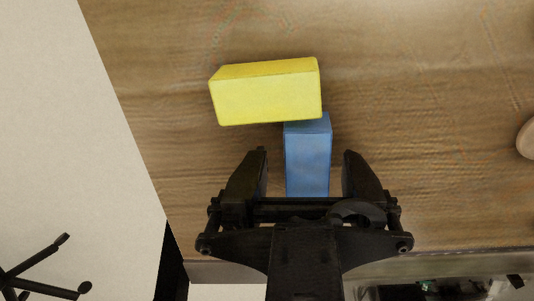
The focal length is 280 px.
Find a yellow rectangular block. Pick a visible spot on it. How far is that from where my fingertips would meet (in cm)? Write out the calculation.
Where the fingertips would meet: at (304, 163), depth ≈ 18.7 cm
Yellow rectangular block: at (294, 101), depth ≈ 15.7 cm
Ahead = object depth − fingertip depth = 15.7 − 18.7 = -3.0 cm
Right of the fingertips ≈ -0.6 cm
Down from the fingertips ≈ -3.8 cm
Distance = √(ahead² + right² + down²) = √((-3.0)² + (-0.6)² + (-3.8)²) = 4.9 cm
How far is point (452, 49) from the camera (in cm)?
17.1
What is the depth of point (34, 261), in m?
1.21
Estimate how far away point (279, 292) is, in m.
0.10
